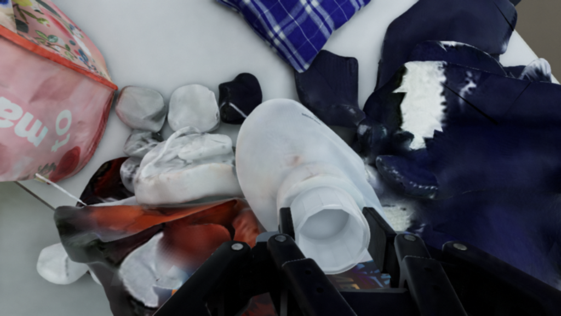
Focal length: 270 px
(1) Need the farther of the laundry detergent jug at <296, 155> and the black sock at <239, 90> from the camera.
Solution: the black sock
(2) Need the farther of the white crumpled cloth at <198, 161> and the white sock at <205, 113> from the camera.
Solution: the white sock
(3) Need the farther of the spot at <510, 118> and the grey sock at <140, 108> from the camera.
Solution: the grey sock at <140, 108>
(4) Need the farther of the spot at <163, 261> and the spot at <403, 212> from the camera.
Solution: the spot at <403, 212>
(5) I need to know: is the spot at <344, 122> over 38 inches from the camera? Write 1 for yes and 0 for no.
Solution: 0
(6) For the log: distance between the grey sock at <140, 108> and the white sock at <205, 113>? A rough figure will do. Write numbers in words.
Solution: four inches
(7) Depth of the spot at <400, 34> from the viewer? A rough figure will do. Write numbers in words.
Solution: sixteen inches
